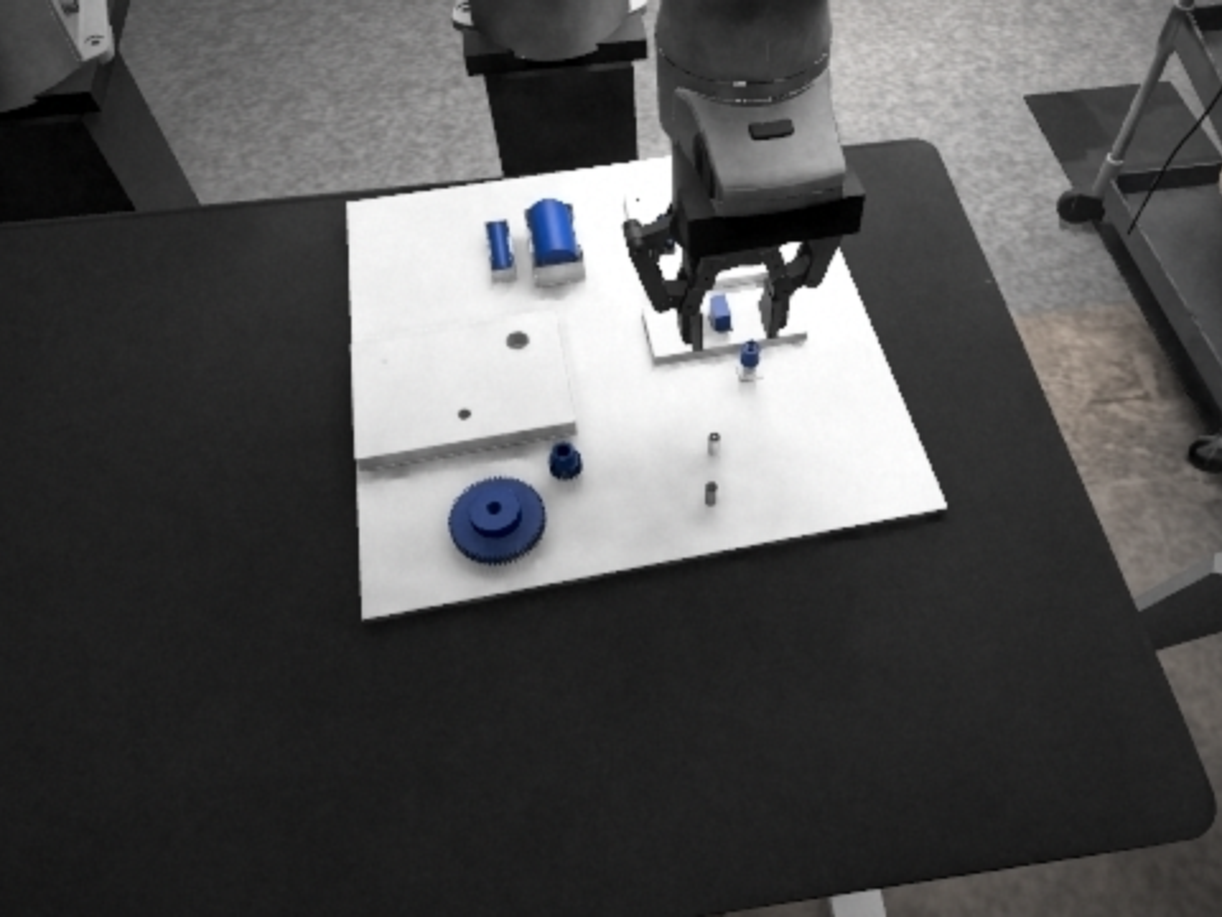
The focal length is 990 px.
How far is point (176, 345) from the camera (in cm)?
74.2
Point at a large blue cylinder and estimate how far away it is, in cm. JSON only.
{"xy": [556, 222], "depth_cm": 76.0}
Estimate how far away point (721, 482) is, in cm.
66.8
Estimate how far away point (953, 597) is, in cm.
62.8
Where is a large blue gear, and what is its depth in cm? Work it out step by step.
Position in the image: (477, 528)
Opposite edges: (448, 520), (546, 520)
Apparent size = 546 − 448 = 98 px
True size ≈ 6.3 cm
Depth = focal length × true size / apparent size = 990 × 6.3 / 98 = 63.6 cm
